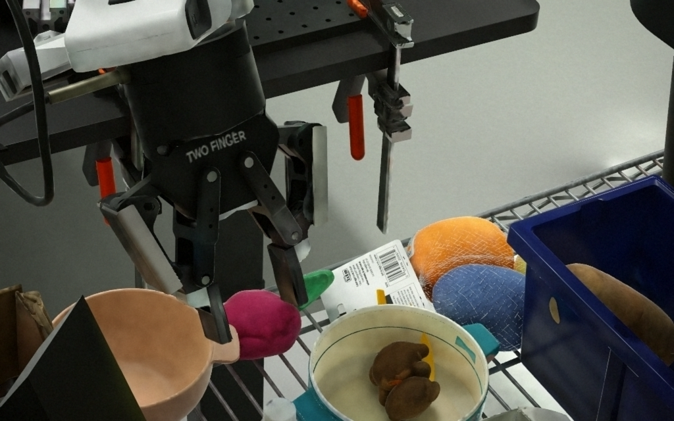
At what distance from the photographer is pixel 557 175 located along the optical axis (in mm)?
2450

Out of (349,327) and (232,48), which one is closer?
(232,48)

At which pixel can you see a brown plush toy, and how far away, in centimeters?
[416, 389], 97.4 centimeters

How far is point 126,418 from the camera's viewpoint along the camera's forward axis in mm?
641

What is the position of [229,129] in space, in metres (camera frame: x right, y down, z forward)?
(-0.060, -0.045, 0.776)

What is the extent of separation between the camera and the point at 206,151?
2.527 feet

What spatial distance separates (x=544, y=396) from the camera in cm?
203.0

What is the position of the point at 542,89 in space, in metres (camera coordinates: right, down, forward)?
(0.394, -0.232, 2.659)

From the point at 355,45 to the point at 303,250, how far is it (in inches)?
20.68

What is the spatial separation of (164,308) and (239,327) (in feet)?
0.186

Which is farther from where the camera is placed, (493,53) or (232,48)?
(493,53)

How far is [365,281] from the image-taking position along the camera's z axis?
1.082 metres

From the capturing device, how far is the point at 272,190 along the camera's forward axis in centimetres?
79.1

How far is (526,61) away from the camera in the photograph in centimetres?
273.4

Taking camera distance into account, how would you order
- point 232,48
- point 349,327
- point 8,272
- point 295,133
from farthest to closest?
1. point 8,272
2. point 349,327
3. point 295,133
4. point 232,48

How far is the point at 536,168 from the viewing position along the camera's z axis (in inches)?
96.99

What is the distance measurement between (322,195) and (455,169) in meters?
1.649

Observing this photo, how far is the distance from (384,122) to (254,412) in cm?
48.2
